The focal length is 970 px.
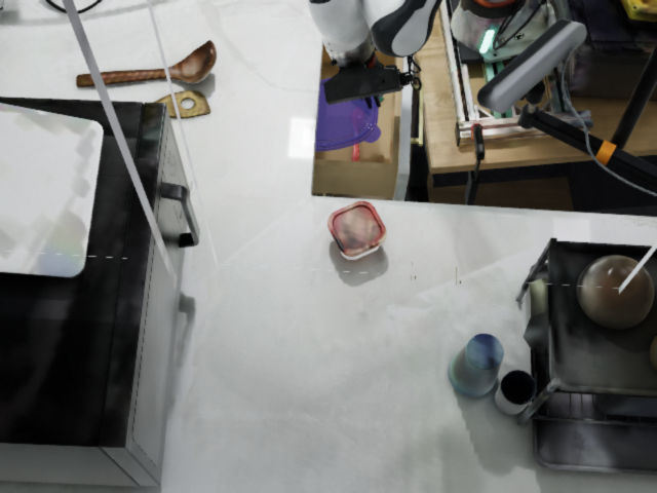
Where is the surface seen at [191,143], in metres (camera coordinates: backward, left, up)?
(-1.805, 0.254, 0.191)

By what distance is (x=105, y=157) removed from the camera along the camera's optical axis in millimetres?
1421

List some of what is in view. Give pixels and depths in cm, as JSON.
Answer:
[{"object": "light wooden utensil", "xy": [201, 105], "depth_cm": 183.2}, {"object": "dark wooden spoon", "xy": [205, 55], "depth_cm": 184.8}]

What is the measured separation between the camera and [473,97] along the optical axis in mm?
2064

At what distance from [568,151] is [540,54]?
0.747 m

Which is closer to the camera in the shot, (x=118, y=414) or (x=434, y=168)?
(x=118, y=414)

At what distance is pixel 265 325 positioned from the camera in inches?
65.65

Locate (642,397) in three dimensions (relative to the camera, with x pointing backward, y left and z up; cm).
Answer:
(-144.7, -46.7, -22.5)

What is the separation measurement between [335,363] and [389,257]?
216mm

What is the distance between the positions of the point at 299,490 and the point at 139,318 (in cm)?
43.0

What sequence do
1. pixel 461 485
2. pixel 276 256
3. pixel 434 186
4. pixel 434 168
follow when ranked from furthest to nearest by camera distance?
1. pixel 434 186
2. pixel 434 168
3. pixel 276 256
4. pixel 461 485

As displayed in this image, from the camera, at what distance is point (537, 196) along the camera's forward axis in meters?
2.784

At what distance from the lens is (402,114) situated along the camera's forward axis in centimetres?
188.0

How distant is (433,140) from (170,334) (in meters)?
0.750

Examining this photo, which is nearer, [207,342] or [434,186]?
[207,342]

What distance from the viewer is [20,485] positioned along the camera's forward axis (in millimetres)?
1559

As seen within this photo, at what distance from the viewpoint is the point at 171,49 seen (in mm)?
1885

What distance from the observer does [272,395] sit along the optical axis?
1.619 m
